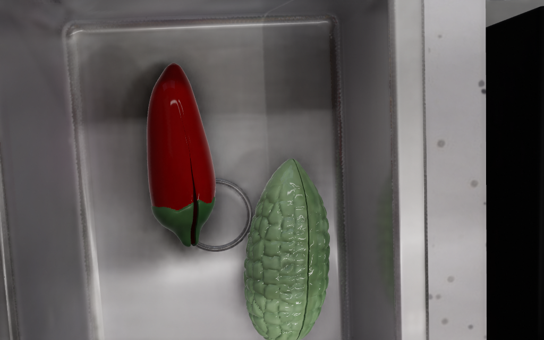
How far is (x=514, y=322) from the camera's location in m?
0.454

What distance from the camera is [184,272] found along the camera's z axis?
0.887 ft

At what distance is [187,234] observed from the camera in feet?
0.789

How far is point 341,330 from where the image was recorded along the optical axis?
27.8 centimetres

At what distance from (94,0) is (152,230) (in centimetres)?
11.8

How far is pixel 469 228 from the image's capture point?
0.209 metres

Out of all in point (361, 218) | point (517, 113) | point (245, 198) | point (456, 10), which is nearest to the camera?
point (456, 10)

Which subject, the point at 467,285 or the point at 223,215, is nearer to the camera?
the point at 467,285

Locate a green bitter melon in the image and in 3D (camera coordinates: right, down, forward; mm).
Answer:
[270,274], at (-1, 49, 233)

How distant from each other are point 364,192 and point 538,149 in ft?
0.791

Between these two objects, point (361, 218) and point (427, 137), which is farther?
point (361, 218)

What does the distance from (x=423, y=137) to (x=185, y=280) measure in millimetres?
148

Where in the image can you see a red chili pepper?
(178,141)

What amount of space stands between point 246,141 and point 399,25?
0.103m

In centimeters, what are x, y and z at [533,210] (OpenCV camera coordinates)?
(21.7, 3.4, 41.5)

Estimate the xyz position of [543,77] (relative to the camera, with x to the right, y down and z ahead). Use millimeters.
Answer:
(216, -73, 398)

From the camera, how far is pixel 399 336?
0.685ft

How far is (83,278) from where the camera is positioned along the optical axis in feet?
0.861

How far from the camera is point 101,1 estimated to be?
22.6 cm
